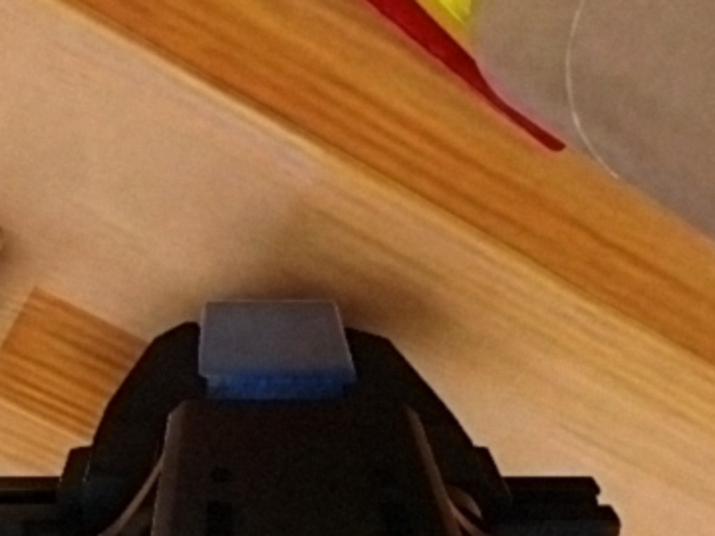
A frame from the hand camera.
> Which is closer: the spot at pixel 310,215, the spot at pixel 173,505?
Between the spot at pixel 310,215 and the spot at pixel 173,505, the lens is nearest to the spot at pixel 173,505.
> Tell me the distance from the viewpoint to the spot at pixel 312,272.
The camera is separated from the spot at pixel 312,272 by 16.9 cm.
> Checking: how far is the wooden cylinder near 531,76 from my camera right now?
The z-distance from the camera to the wooden cylinder near 531,76 is 7.5 cm.
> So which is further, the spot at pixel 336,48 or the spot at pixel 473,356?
Of the pair the spot at pixel 336,48 and the spot at pixel 473,356, the one farther out is the spot at pixel 473,356.
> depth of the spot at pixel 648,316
From where the picture was taken, the spot at pixel 648,316 is about 18.6 cm away.
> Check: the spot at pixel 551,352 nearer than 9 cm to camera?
No
